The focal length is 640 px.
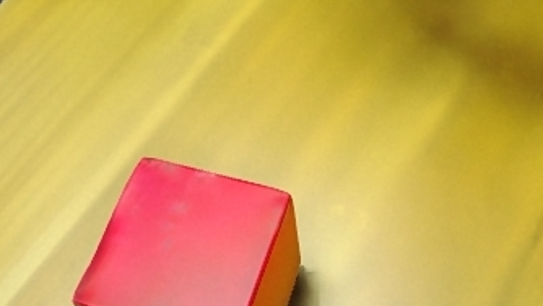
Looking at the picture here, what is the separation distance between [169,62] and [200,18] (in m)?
0.022

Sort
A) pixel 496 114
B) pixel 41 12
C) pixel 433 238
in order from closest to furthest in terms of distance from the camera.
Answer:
pixel 433 238 → pixel 496 114 → pixel 41 12

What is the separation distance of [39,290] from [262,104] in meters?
0.089

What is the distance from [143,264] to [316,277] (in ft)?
0.183

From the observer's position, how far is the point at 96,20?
24.1 cm

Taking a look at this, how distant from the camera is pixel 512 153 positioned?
0.630 feet

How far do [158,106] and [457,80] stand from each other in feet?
0.322

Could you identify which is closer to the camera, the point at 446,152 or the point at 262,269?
the point at 262,269

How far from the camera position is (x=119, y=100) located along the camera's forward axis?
0.218 meters

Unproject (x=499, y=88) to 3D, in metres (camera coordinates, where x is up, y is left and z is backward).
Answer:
(0.020, -0.072, -0.205)

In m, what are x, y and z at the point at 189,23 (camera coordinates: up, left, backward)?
(0.047, 0.030, -0.235)

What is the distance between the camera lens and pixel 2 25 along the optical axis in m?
0.245

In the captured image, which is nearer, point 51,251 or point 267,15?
point 51,251

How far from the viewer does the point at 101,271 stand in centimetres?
14.0

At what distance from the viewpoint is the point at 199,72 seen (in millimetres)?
221

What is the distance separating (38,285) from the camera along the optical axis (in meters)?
0.183

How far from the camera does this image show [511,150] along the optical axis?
0.193 meters

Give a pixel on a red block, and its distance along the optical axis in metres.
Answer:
(199,235), 0.142 metres
